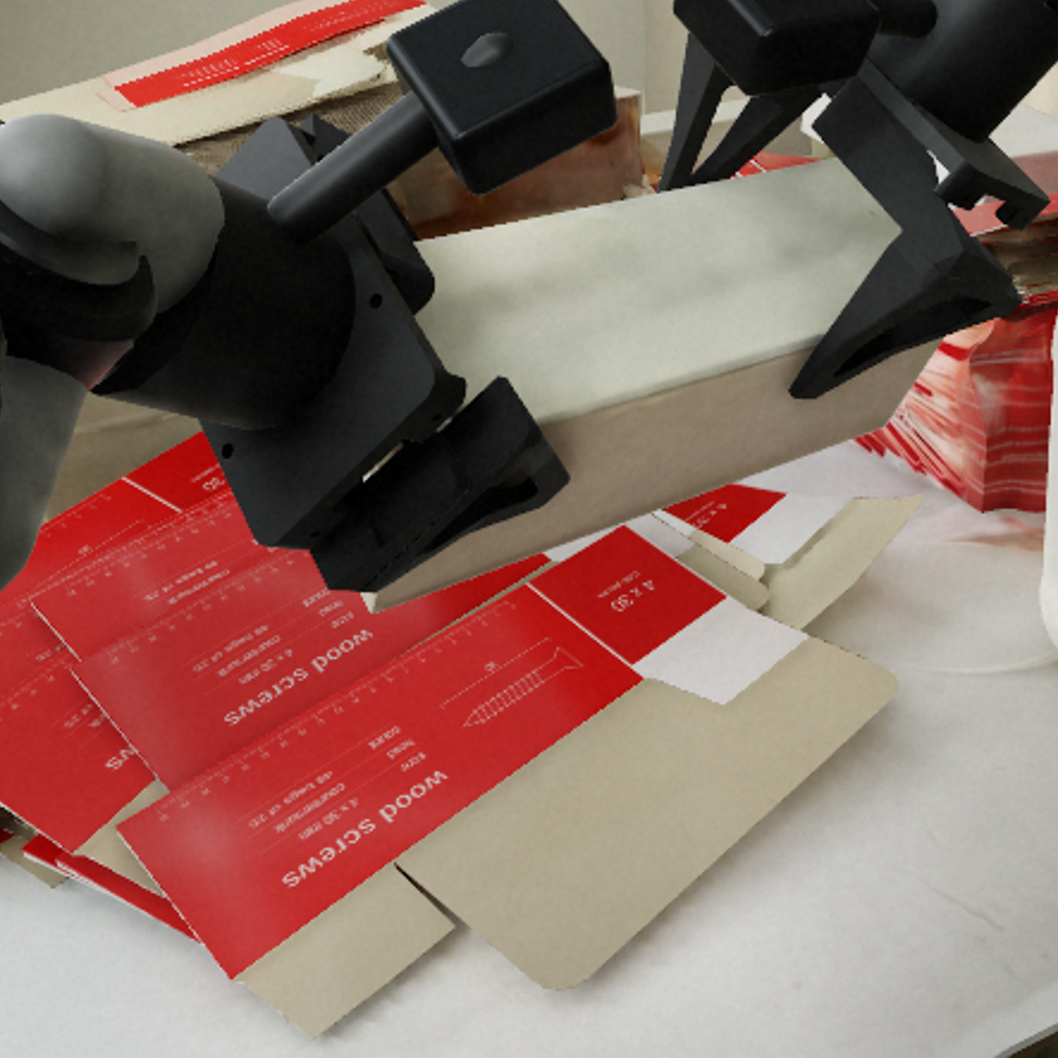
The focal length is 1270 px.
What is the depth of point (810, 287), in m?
0.434
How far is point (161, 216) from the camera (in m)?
0.246
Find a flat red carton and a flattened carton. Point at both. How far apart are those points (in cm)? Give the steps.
Flat red carton: at (605, 681), depth ≈ 64.3 cm
Flattened carton: at (259, 34), depth ≈ 102.2 cm
Difference across the image ≈ 51.6 cm
Depth difference = 102.2 − 64.3 = 37.9 cm
Distance = √(difference across the image² + depth difference²) = √(51.6² + 37.9²) = 64.0 cm
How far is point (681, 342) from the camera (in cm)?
39.9
